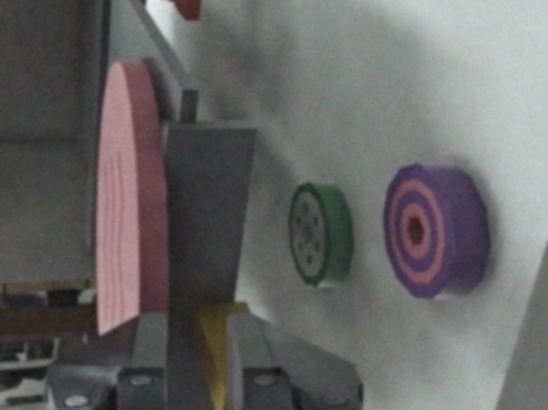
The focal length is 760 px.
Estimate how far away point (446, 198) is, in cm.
18.2
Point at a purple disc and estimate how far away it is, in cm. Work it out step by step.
Position in the image: (440, 201)
Opposite edges: (437, 163), (437, 298)
Size in the image = 298 - 163 = 135 px
Real size ≈ 3.3 cm
Depth = focal length · real size / size in the image = 760 · 3.3 / 135 = 18.6 cm
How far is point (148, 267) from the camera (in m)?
0.199
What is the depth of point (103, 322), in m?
0.293
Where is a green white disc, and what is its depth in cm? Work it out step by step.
Position in the image: (333, 221)
Opposite edges: (321, 181), (321, 286)
Size in the image = 286 - 181 = 105 px
Real size ≈ 3.5 cm
Depth = focal length · real size / size in the image = 760 · 3.5 / 105 = 25.3 cm
